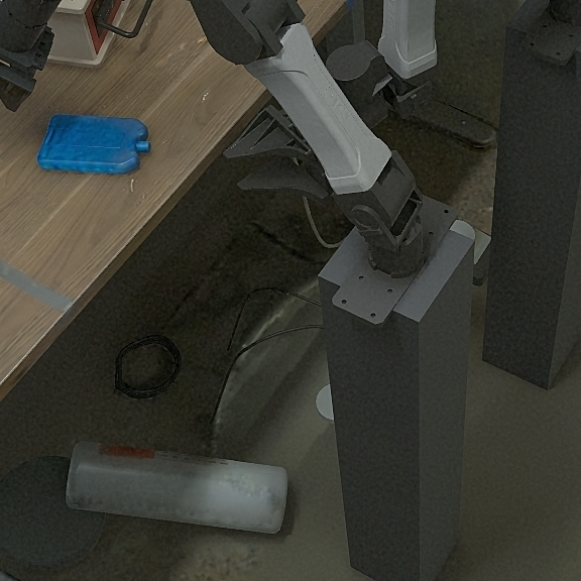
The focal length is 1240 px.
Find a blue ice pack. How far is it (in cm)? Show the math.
Position in the image: (109, 141)
Opposite edges: (43, 141), (151, 147)
Size in pixels = √((151 − 43)² + (147 − 141)²) = 108 px
Actual size ≈ 14.4 cm
Distance = focal length × actual size ÷ size in pixels = 1240 × 14.4 ÷ 108 = 165.3 cm
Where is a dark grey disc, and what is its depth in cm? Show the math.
Position in the image: (51, 530)
Opposite edges: (12, 469), (74, 563)
Size in pixels = √((74 − 12)² + (563 − 469)²) = 113 px
Actual size ≈ 20.9 cm
Distance = focal length × actual size ÷ size in pixels = 1240 × 20.9 ÷ 113 = 229.3 cm
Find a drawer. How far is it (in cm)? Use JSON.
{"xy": [98, 9], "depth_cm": 170.7}
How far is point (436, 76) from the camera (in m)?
2.791
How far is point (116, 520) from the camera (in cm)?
227.7
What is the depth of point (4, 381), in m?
1.435
